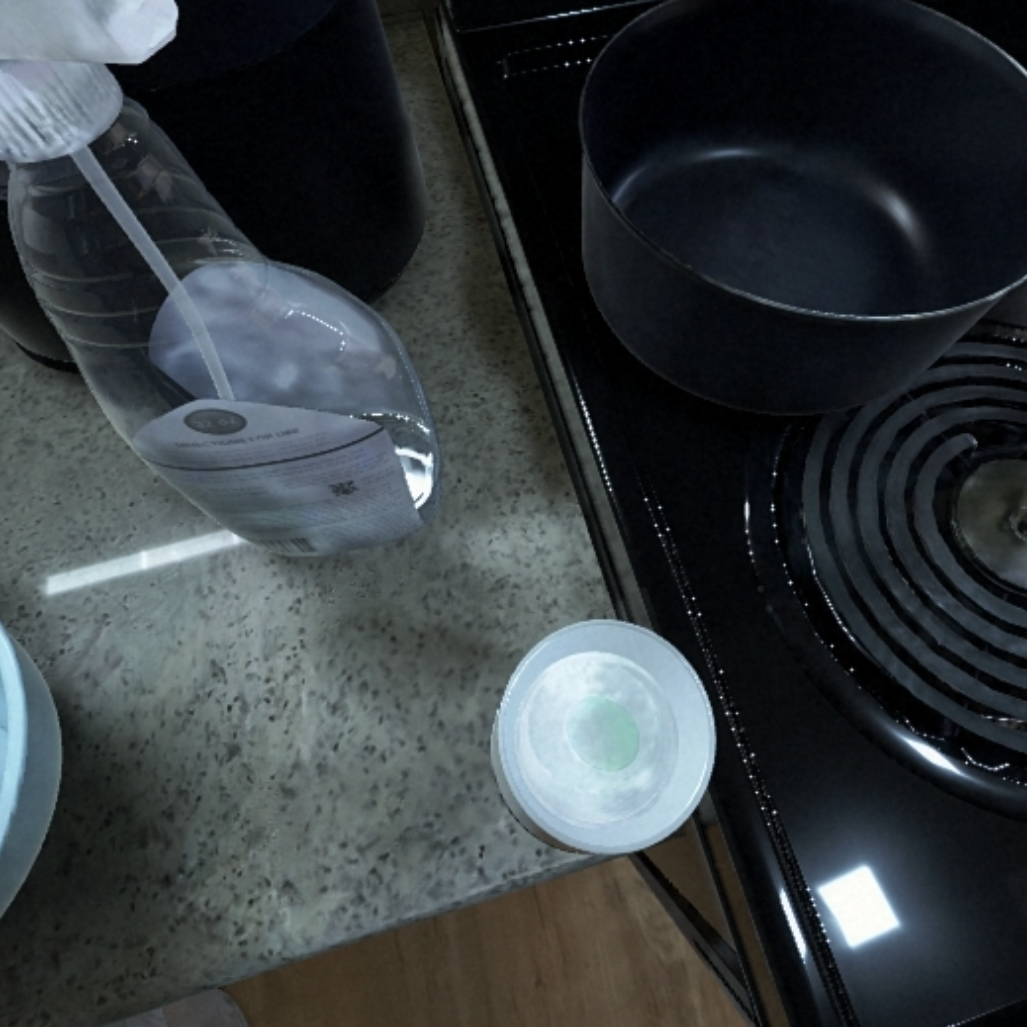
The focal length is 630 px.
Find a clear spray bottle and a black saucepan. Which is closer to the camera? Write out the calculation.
Clear spray bottle: at (99, 242), depth ≈ 15.2 cm
Black saucepan: at (729, 149), depth ≈ 35.2 cm
Comparison: 15.2 < 35.2
Closer: clear spray bottle
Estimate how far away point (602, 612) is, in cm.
31.5
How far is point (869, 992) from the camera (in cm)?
21.2
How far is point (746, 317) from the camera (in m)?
0.221
